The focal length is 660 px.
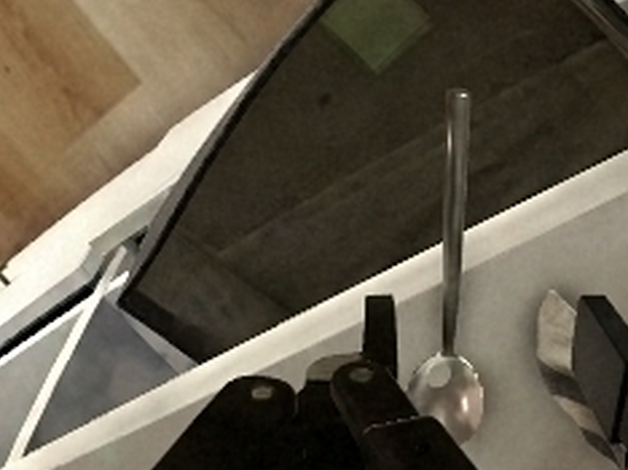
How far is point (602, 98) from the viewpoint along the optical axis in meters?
0.396

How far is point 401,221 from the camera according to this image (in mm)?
451

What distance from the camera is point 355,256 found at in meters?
0.466

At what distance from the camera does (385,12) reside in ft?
1.271

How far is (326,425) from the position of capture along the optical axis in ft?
0.379

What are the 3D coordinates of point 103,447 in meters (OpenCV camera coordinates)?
(-0.110, 0.106, 0.315)

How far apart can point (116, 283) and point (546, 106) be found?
355 mm

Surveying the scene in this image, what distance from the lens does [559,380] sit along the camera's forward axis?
24.6 centimetres

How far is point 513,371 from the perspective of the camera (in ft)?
0.876

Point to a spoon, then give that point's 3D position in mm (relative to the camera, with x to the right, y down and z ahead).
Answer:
[462, 388], at (63, 65, 271)

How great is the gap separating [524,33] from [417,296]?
0.220m

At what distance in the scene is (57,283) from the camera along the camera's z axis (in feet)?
1.807

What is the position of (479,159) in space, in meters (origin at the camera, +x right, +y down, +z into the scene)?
(0.108, -0.051, 0.425)

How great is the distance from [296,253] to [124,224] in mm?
152

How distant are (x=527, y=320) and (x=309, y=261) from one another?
0.236 metres
